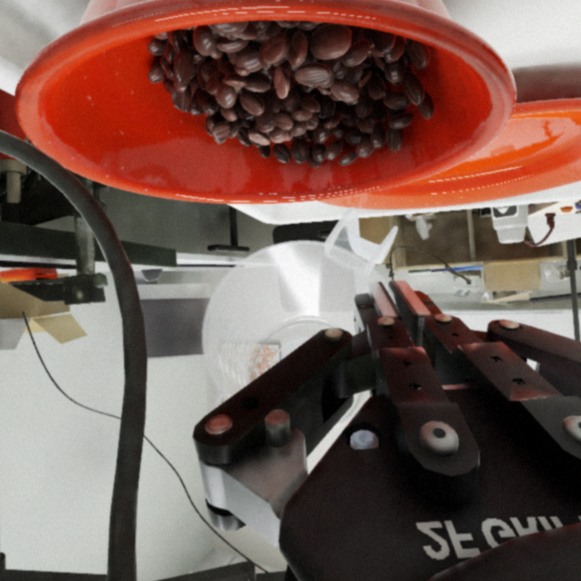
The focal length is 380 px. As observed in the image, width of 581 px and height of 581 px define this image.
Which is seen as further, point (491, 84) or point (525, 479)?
point (491, 84)

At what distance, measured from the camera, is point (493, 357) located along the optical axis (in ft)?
0.32

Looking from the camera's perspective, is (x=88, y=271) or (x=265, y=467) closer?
(x=265, y=467)

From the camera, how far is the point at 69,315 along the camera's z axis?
4.126 feet

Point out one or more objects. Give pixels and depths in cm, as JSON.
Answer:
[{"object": "coffee beans", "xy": [219, 83], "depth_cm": 13.1}]

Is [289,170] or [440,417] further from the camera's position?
[289,170]

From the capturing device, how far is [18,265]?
12.72 inches

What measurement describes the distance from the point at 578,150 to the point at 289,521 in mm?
351

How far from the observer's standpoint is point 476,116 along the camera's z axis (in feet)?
0.41

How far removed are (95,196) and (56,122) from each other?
0.851 feet

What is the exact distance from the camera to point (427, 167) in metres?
0.17

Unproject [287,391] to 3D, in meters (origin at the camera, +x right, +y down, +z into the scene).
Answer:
(-0.001, 0.025, 0.097)

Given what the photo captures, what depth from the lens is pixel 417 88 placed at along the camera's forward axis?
133 millimetres

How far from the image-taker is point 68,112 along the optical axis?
122mm

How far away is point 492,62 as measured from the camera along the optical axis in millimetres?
83

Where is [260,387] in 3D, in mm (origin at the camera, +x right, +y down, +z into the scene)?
(-8, 25, 100)

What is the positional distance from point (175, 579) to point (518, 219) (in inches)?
27.98
